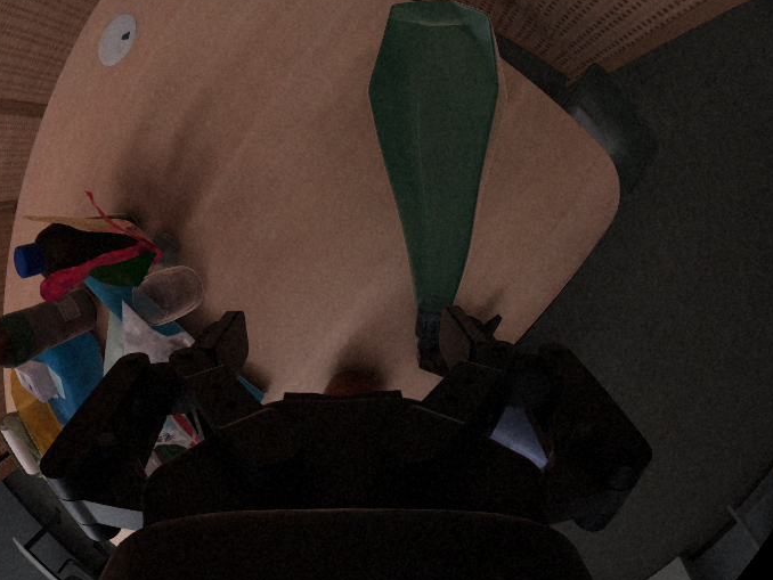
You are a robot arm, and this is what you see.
gripper approach distance the colourful feather toy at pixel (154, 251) = 0.182 m
tool tip to the dark drink bottle at pixel (0, 340) = 0.398 m
fingertip plane to the surface at (283, 328) = 0.185 m
fingertips to the clear glass at pixel (157, 303) = 0.275 m
